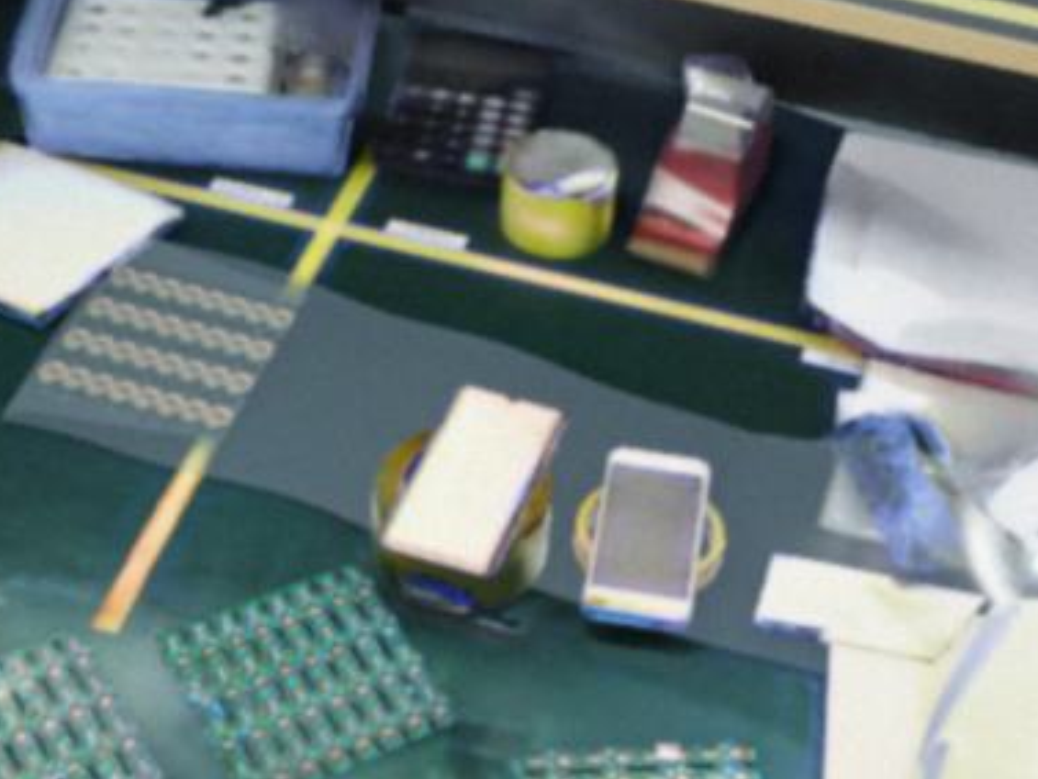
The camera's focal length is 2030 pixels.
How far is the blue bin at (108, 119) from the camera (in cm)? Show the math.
Physical span ~ 26.2 cm
Edge pixels: (8, 47), (368, 78)
Span in the image = sqrt((368 - 8)**2 + (78 - 47)**2) = 361 px
Depth = focal length * physical span / span in the image = 2030 * 26.2 / 361 = 147.3 cm
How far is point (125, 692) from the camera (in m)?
1.179
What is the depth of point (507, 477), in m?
1.246
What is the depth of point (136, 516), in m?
1.276
